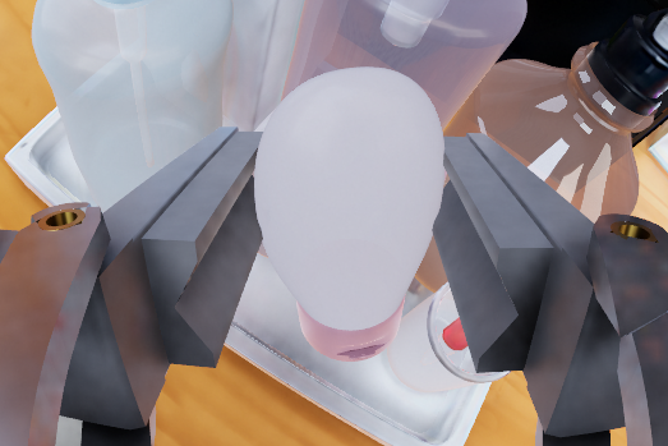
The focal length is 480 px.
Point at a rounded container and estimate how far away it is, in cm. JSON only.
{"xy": [379, 148], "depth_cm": 8.7}
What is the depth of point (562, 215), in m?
0.067
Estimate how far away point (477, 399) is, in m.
0.205
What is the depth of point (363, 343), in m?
0.127
